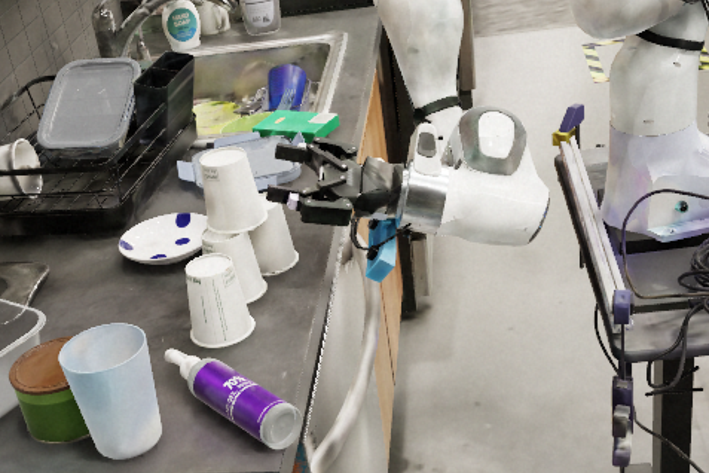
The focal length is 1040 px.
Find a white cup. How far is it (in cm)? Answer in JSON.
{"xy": [220, 168], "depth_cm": 125.8}
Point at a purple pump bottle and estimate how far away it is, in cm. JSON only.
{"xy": [269, 423], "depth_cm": 103.2}
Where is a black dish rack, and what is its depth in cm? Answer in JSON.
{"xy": [79, 198], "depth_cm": 167.3}
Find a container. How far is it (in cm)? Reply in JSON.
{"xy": [92, 109], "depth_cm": 172.4}
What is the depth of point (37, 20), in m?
2.02
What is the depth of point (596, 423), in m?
2.35
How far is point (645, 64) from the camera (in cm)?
134.8
